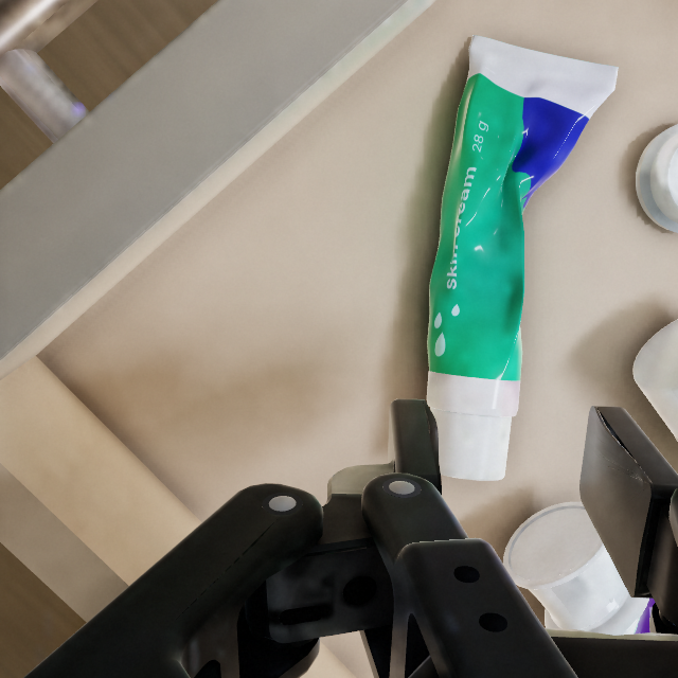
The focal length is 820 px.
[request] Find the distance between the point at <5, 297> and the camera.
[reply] roughly 116 mm
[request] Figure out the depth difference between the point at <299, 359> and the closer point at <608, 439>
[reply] roughly 74 mm
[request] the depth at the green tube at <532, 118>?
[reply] roughly 217 mm
